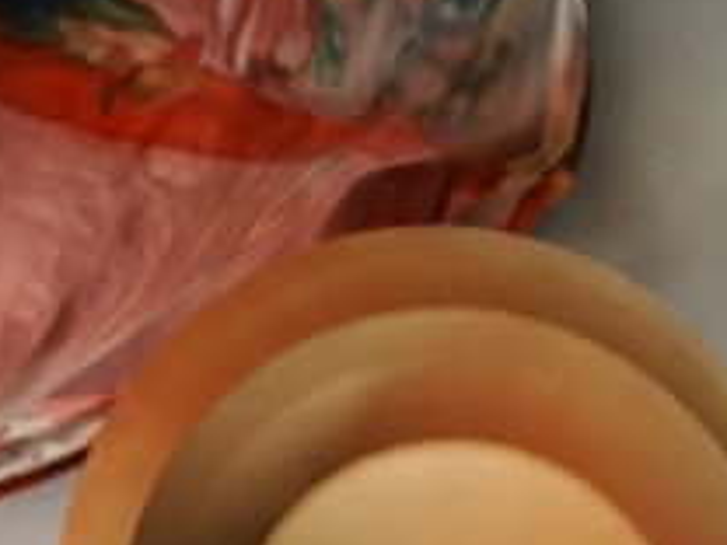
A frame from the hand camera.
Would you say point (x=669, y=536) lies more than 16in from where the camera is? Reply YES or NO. NO
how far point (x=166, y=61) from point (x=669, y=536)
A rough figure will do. 5in
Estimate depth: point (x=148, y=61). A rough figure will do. 11in
